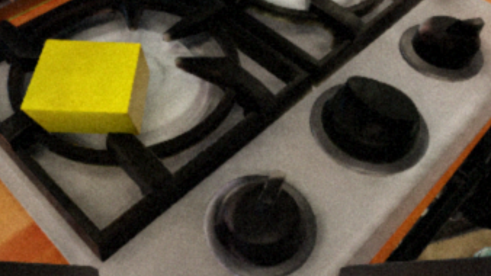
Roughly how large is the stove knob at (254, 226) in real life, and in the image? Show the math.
Actual size ~ 3.7 cm
Edges: (220, 243), (300, 204)
Apparent size = sqrt((300 - 220)**2 + (243 - 204)**2) = 89 px
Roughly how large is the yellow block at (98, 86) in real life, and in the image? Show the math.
Actual size ~ 5.0 cm
Edges: (29, 84), (147, 89)
Apparent size = sqrt((147 - 29)**2 + (89 - 84)**2) = 118 px
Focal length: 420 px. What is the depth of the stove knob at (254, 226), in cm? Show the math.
Depth = focal length * actual size / apparent size = 420 * 3.7 / 89 = 17.5 cm
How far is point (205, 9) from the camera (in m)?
0.23
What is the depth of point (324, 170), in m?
0.20
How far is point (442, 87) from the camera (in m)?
0.23
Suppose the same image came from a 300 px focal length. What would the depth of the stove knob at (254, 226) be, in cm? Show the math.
Depth = focal length * actual size / apparent size = 300 * 3.7 / 89 = 12.5 cm
